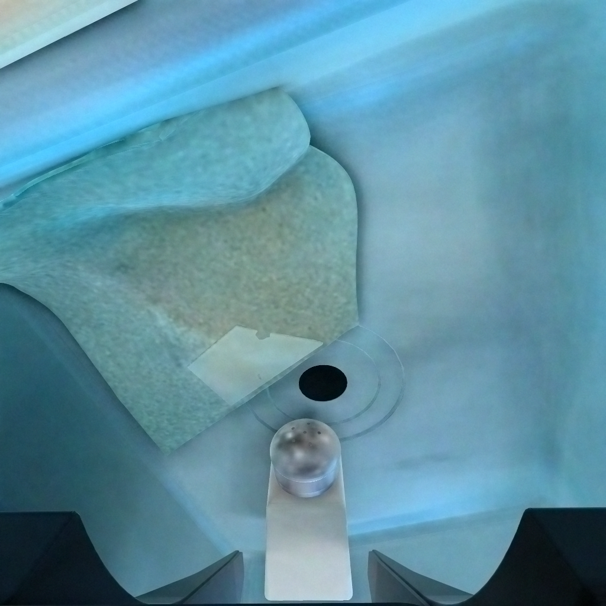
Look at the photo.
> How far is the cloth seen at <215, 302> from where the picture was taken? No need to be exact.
12 cm
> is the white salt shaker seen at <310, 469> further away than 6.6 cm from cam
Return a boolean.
true
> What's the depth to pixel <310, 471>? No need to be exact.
13 cm
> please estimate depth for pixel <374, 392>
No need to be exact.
15 cm
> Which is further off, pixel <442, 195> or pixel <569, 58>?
pixel <442, 195>
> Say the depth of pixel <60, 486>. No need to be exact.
12 cm
